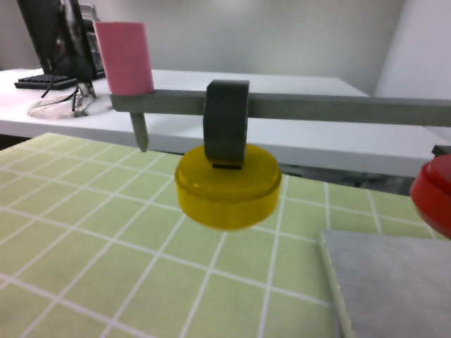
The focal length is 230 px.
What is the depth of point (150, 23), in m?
0.941
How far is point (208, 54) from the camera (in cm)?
92.4
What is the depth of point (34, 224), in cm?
19.0
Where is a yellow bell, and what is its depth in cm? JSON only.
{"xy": [240, 179], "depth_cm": 8.7}
